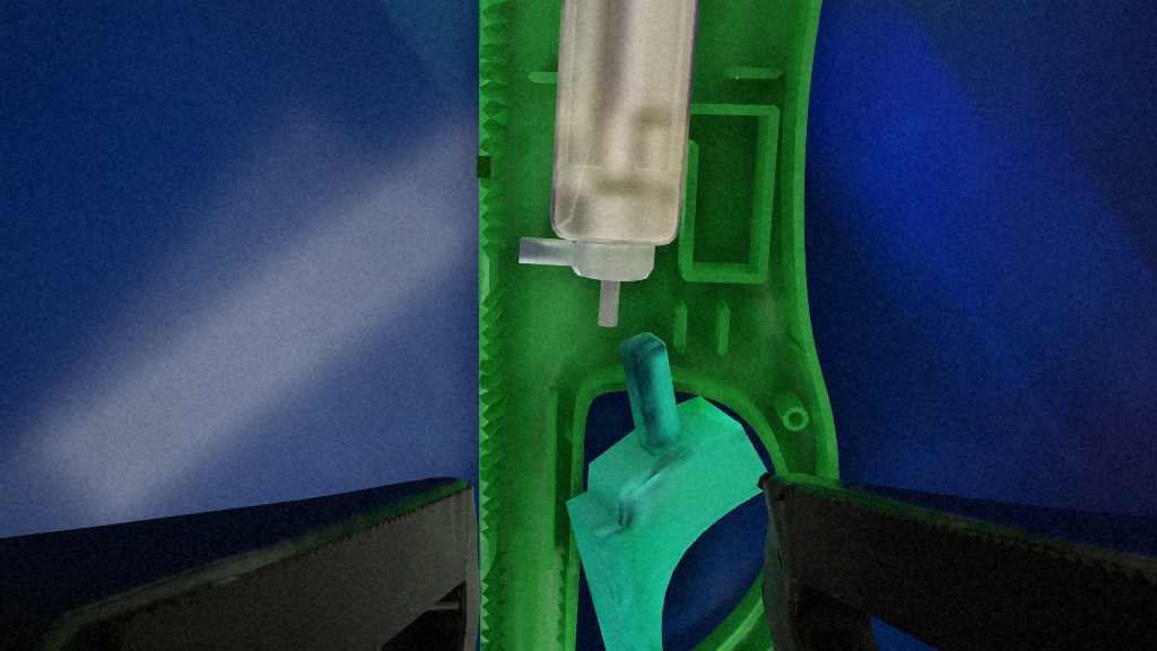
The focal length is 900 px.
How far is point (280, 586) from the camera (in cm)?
3.7
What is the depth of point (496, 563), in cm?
11.5
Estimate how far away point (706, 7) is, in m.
0.102
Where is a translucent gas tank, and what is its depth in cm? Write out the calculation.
Position in the image: (618, 127)
Endpoints: (553, 146), (685, 169)
Apparent size = sqrt((685 - 553)^2 + (169 - 146)^2) = 134 px
Real size: about 1.4 cm
Distance from the camera = focal length * real size / apparent size = 900 * 1.4 / 134 = 9.4 cm
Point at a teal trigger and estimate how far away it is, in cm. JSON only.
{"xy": [634, 563], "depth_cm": 10.3}
